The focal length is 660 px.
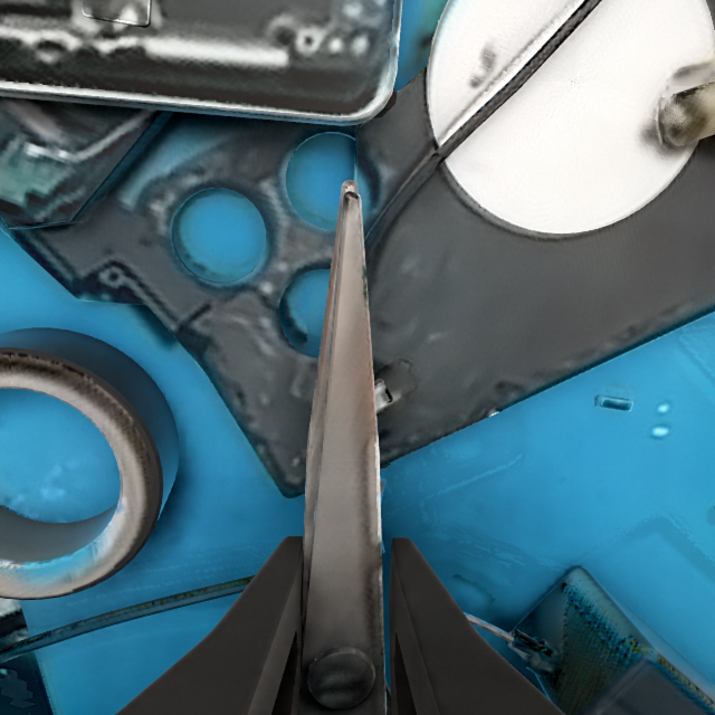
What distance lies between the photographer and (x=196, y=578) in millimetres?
152

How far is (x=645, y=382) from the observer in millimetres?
152

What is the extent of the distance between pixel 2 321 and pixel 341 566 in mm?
88

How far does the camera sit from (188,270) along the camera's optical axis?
13.3cm

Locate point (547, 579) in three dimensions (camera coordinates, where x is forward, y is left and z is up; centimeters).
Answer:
(16.1, -4.7, -5.4)

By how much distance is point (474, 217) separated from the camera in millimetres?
132

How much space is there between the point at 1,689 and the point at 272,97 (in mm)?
147

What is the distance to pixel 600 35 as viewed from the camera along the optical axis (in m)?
0.124

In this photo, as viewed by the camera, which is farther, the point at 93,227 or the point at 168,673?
the point at 93,227

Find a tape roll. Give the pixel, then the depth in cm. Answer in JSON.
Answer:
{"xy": [50, 371], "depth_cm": 11.7}

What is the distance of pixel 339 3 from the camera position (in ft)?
0.336

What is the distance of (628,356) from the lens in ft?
0.493

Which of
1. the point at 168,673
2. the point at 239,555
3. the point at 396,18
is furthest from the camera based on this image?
the point at 239,555

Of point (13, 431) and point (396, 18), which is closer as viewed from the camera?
point (396, 18)

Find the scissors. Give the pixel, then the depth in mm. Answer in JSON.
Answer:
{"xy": [339, 441], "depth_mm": 95}

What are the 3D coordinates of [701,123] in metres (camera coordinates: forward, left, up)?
(0.121, -0.063, 0.043)

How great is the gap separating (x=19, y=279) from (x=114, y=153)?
3.6 centimetres

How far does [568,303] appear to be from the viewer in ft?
0.457

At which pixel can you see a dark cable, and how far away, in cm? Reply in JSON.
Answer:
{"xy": [93, 621], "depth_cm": 14.5}

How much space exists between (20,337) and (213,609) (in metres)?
0.076
